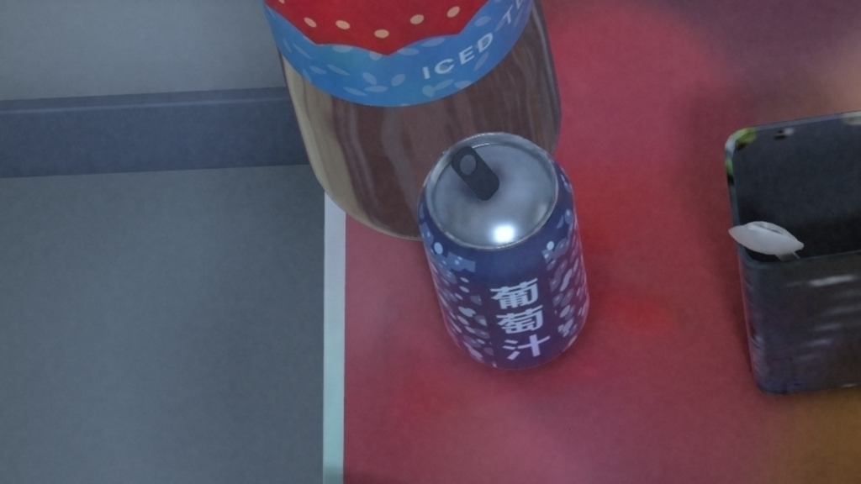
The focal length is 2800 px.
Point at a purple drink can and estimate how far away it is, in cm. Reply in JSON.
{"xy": [502, 207], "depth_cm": 112.9}
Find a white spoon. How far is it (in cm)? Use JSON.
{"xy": [771, 245], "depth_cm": 106.6}
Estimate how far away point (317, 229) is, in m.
2.10
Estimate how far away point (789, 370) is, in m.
1.17
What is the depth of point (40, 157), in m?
2.12
